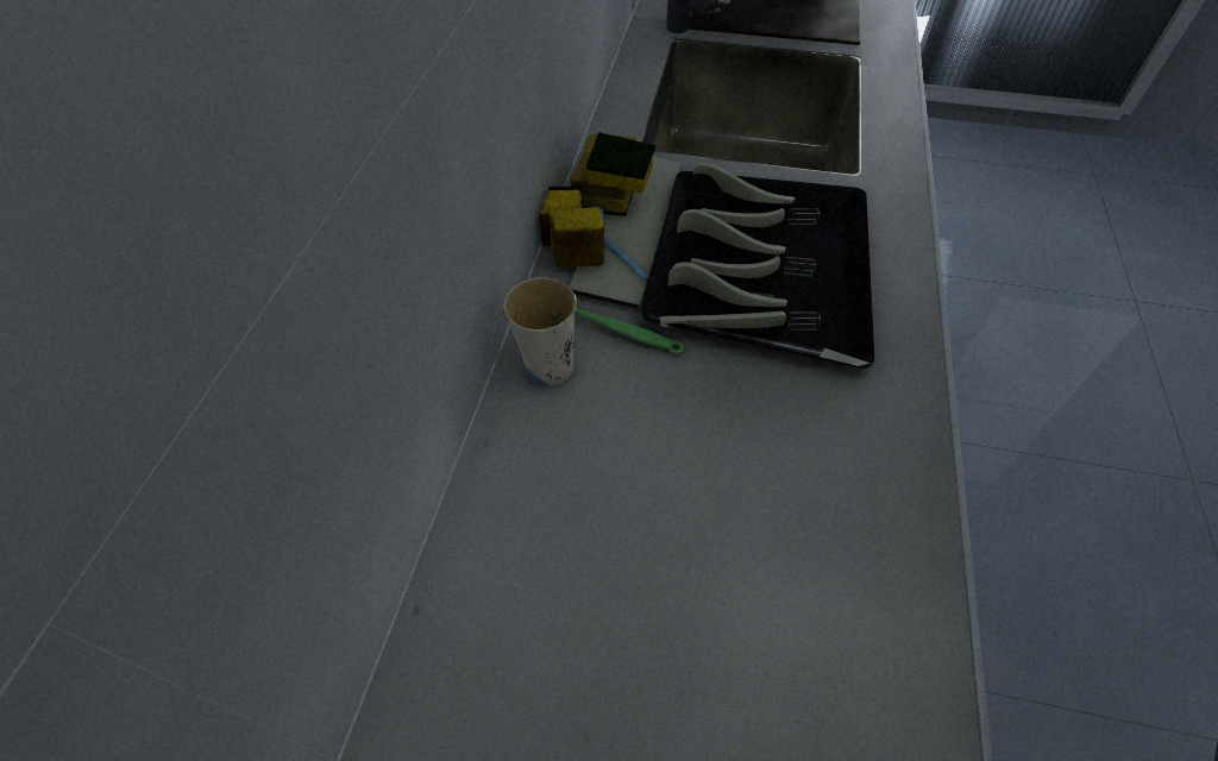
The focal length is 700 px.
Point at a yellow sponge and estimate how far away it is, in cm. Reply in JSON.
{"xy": [572, 250], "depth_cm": 100.1}
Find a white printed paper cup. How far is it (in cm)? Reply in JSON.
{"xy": [553, 301], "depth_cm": 87.8}
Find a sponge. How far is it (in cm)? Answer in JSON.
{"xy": [621, 158], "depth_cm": 103.8}
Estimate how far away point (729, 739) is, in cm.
66.1
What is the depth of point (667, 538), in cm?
78.3
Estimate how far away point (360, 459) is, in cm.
60.2
